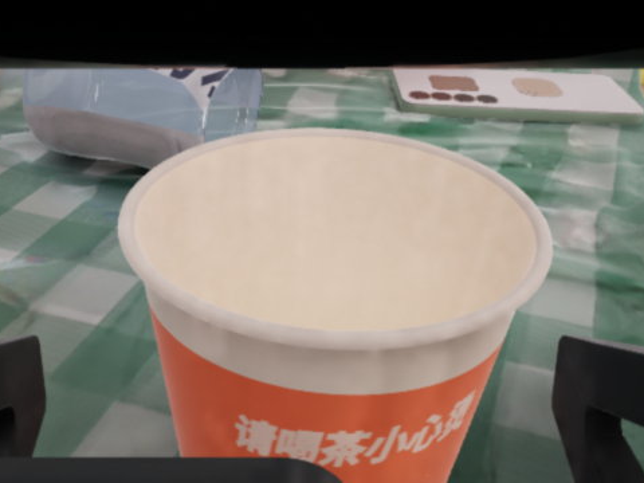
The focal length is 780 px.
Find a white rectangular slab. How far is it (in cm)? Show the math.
Location: (475, 102)
Edge pixels: (394, 89), (635, 100)
Apparent span = sqrt((635 - 394)^2 + (100 - 89)^2) = 241 px
Real span ≈ 16.6 cm
Depth = focal length * real span / apparent span = 780 * 16.6 / 241 = 53.7 cm
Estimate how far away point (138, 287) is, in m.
0.33
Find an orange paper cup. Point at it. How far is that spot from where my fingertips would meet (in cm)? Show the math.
Where the fingertips would meet: at (299, 369), depth ≈ 13.7 cm
Orange paper cup: at (362, 290), depth ≈ 22.3 cm
Forward = object depth - fingertip depth = 22.3 - 13.7 = 8.6 cm
Right of the fingertips ≈ 1.9 cm
Down from the fingertips ≈ -0.8 cm
Distance = sqrt(forward^2 + right^2 + down^2) = sqrt(8.6^2 + 1.9^2 + (-0.8)^2) = 8.8 cm
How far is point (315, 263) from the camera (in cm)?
22.2
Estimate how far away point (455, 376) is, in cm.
15.1
